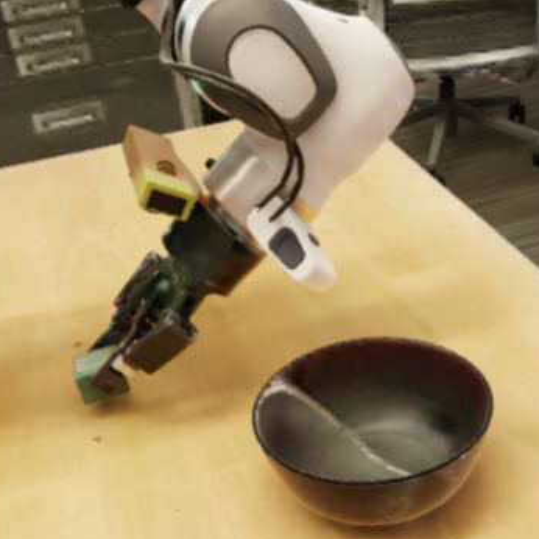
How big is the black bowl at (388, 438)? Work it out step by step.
Physical size ≈ 16.5 cm
Opposite edges: (254, 430), (487, 430)
Size in pixels = 487 - 254 = 233 px
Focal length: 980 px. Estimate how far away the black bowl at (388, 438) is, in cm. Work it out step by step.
Distance from the camera = focal length · physical size / size in pixels = 980 · 16.5 / 233 = 69.4 cm
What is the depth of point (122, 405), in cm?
83.1
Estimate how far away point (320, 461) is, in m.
0.735
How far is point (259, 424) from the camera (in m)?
0.693
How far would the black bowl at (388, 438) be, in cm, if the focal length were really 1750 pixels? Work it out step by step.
Distance from the camera = focal length · physical size / size in pixels = 1750 · 16.5 / 233 = 123.9 cm
